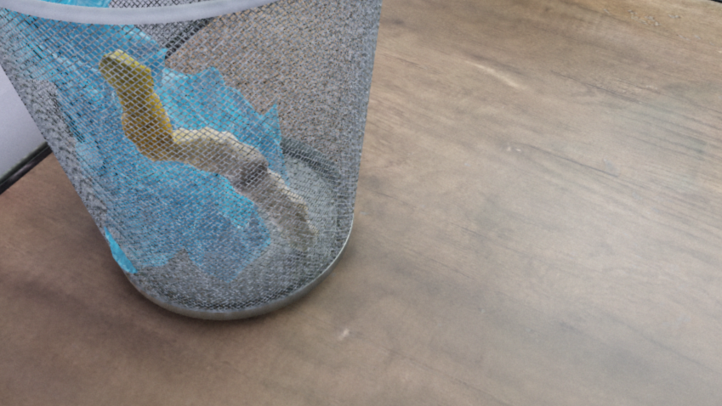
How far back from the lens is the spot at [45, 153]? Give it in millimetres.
It's 652 millimetres away.

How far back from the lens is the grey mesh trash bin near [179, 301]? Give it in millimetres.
It's 513 millimetres away.

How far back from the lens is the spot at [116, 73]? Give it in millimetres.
It's 339 millimetres away.

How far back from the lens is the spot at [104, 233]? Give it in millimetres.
It's 492 millimetres away.

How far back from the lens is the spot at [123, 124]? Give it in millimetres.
It's 384 millimetres away.

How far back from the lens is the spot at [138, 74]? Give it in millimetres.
It's 338 millimetres away.

